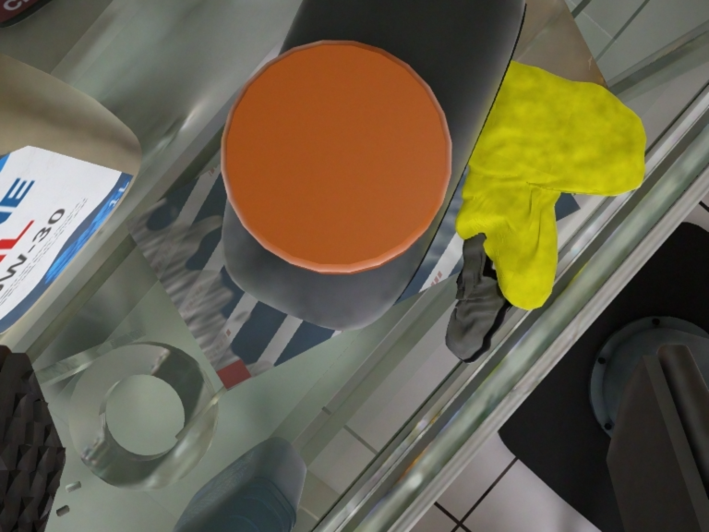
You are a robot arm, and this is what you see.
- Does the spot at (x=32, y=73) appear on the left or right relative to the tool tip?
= left
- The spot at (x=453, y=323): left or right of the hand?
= right
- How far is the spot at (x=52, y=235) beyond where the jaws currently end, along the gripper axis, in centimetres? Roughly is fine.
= 18
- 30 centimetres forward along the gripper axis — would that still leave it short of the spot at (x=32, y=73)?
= No
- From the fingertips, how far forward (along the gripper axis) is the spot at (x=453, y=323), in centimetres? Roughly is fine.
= 19
